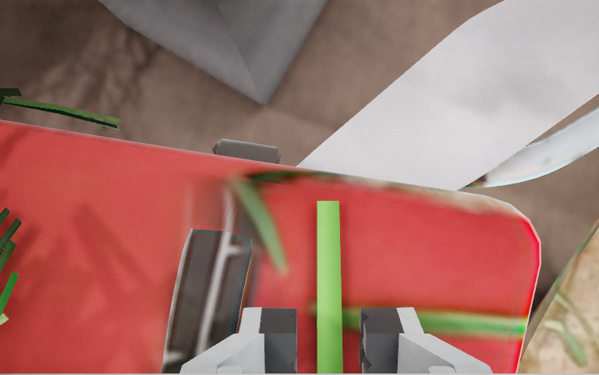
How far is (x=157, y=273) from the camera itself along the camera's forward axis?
18.3cm

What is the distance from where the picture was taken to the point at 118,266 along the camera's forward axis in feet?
0.598

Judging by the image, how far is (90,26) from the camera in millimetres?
549

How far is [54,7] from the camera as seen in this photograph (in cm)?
54.9

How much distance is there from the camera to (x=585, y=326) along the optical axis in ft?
1.558

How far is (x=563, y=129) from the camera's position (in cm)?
27.3

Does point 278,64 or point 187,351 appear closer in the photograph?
point 187,351

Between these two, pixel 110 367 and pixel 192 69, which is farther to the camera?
pixel 192 69

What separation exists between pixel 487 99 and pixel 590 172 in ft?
1.111

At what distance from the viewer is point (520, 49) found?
0.260 m

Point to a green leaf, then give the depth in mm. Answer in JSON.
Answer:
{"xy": [332, 241], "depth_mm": 178}

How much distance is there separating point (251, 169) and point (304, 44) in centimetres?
38.5

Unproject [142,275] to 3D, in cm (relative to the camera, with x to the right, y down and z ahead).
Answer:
(-4.6, 2.6, 18.2)

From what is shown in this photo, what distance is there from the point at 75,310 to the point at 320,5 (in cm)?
39.4

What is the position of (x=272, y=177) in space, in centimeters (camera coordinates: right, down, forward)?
(-0.8, -0.3, 18.3)

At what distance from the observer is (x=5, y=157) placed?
0.596ft

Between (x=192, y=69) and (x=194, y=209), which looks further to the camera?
(x=192, y=69)

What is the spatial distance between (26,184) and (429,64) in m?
0.161
